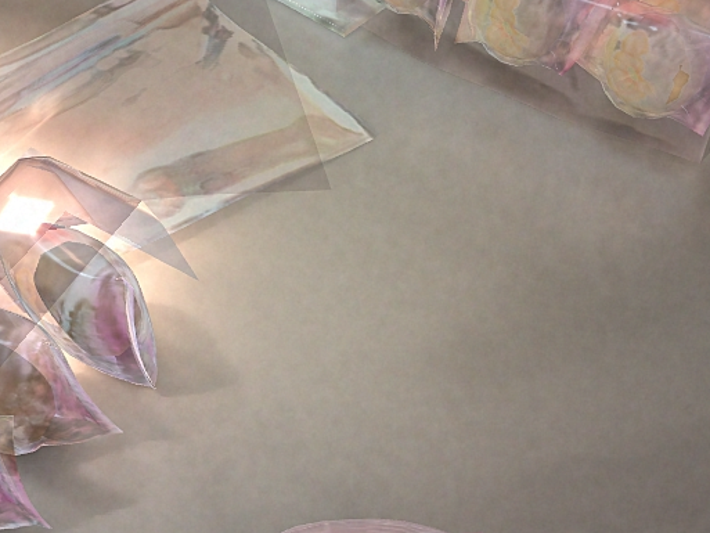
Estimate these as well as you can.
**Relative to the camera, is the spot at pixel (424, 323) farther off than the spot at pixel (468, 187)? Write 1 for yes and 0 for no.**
0

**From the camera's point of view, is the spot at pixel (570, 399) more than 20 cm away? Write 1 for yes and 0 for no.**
1

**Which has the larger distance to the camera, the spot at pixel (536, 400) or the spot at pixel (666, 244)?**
The spot at pixel (666, 244)

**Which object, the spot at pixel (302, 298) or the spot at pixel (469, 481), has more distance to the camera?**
The spot at pixel (302, 298)

